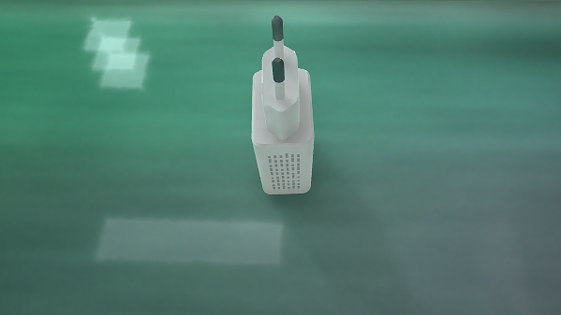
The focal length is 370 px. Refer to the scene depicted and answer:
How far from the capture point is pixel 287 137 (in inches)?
5.79

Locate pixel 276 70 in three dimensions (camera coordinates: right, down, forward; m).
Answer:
(-0.001, -0.028, 0.119)

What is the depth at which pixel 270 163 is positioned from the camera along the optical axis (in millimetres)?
159

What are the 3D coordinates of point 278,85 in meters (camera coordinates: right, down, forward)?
(-0.001, -0.024, 0.126)

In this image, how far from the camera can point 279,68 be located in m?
0.118

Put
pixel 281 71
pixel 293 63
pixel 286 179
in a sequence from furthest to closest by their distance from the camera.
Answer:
pixel 286 179, pixel 293 63, pixel 281 71

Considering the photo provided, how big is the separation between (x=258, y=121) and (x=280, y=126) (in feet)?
0.052

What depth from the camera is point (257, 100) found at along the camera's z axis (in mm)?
156

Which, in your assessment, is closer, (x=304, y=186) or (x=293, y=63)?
(x=293, y=63)

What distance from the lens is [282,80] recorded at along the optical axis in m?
0.124

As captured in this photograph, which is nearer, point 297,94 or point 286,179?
point 297,94

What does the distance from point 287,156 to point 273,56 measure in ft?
0.132

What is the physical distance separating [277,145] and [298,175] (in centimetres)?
2.9

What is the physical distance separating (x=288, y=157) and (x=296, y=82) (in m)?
0.033

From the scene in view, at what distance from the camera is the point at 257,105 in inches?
6.10

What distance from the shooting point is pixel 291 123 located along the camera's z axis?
0.141 m

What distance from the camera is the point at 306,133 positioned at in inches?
5.81
